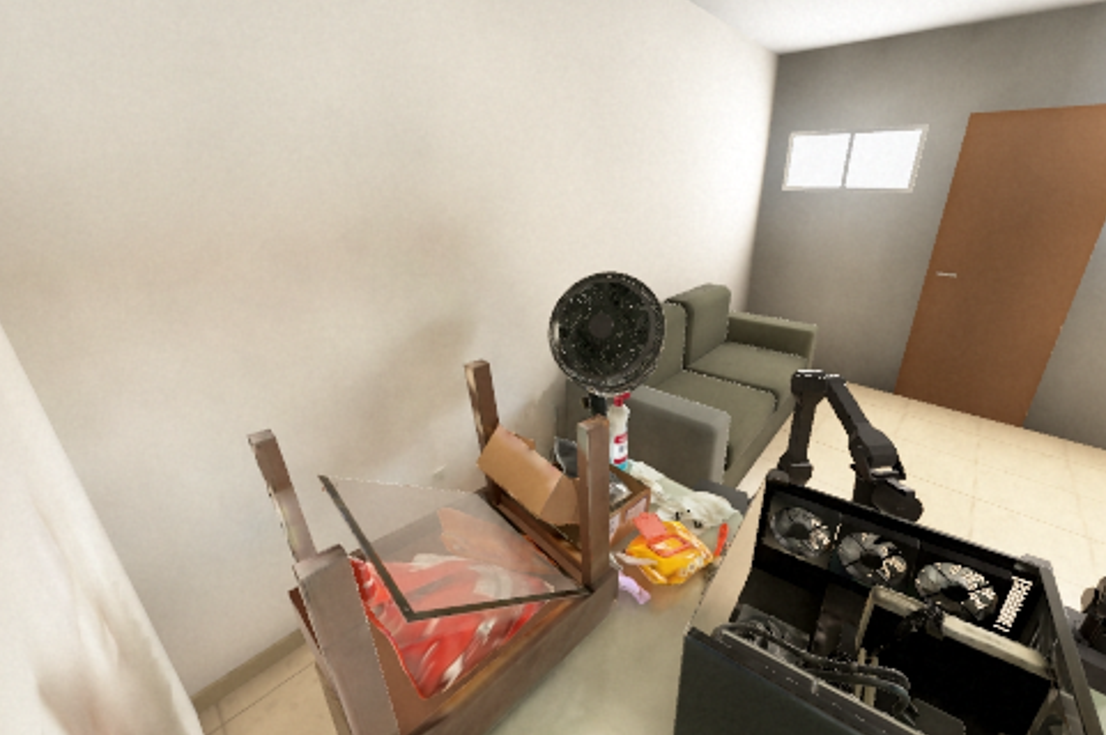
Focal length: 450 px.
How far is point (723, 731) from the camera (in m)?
0.60
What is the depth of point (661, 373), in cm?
281.1
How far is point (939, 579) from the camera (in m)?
0.77
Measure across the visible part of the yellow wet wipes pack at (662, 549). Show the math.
Real size ≈ 17.3 cm
Endpoints: (632, 519), (689, 576)
Apparent size = √((689 - 632)² + (576 - 519)²) = 81 px
